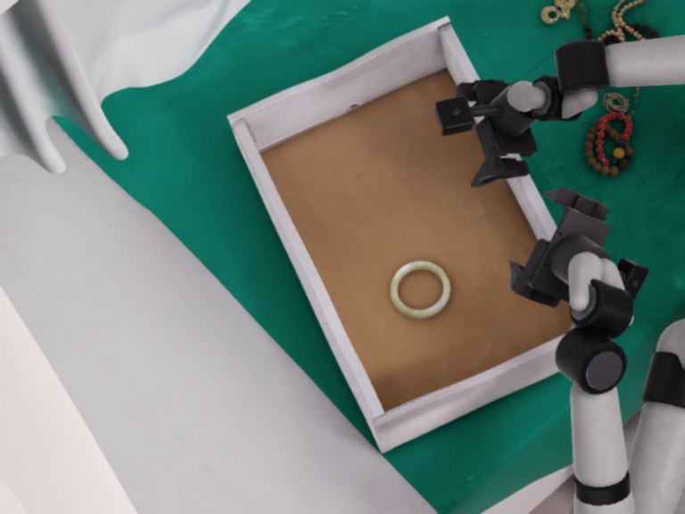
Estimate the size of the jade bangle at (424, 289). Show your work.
True span ~ 8.0 cm
Endpoints: (390, 289), (450, 289)
Span in pixels = 450 - 390 = 60 px
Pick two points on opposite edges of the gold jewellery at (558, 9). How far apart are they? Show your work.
True span ~ 5.3 cm
Endpoints: (540, 16), (576, 4)
Span in pixels = sqrt((576 - 540)**2 + (16 - 4)**2) = 38 px
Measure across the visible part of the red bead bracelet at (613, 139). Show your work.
True span ~ 3.9 cm
Endpoints: (597, 135), (625, 142)
Span in pixels = sqrt((625 - 597)**2 + (142 - 135)**2) = 29 px
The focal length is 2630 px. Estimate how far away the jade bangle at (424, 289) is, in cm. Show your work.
Depth = focal length * true span / span in pixels = 2630 * 8.0 / 60 = 350.7 cm
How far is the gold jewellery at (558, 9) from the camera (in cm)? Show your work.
Depth = focal length * true span / span in pixels = 2630 * 5.3 / 38 = 366.8 cm
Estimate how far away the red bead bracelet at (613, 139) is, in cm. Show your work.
Depth = focal length * true span / span in pixels = 2630 * 3.9 / 29 = 353.7 cm
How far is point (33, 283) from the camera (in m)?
3.620
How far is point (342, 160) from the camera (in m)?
3.631
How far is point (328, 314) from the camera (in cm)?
344.5
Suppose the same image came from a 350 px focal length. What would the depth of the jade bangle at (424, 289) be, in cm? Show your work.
Depth = focal length * true span / span in pixels = 350 * 8.0 / 60 = 46.7 cm
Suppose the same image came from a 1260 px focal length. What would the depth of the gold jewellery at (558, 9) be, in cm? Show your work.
Depth = focal length * true span / span in pixels = 1260 * 5.3 / 38 = 175.7 cm
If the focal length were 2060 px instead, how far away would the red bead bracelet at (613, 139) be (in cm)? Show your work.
Depth = focal length * true span / span in pixels = 2060 * 3.9 / 29 = 277.0 cm
